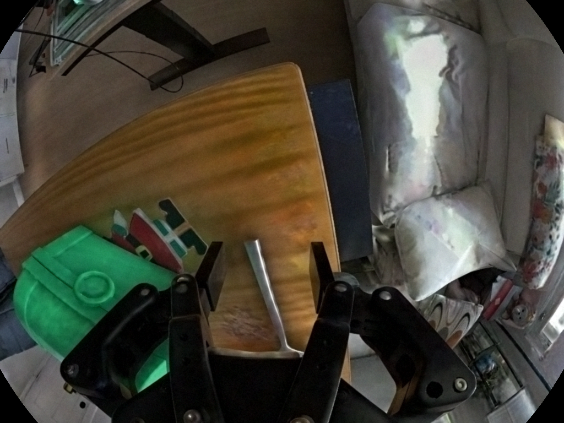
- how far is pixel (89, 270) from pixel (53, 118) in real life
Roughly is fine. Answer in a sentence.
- Taking depth into account, pixel (53, 118) and pixel (89, 270) are 187 cm apart.
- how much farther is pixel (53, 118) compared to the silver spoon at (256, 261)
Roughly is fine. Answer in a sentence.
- Along the depth axis, pixel (53, 118) lies beyond the silver spoon at (256, 261) by 76 cm.
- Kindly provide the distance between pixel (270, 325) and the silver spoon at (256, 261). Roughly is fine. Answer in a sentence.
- The actual distance between pixel (270, 325) and the silver spoon at (256, 261) is close to 8 cm.
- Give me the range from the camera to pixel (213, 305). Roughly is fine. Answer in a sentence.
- Pixel (213, 305) is at a depth of 10 cm.
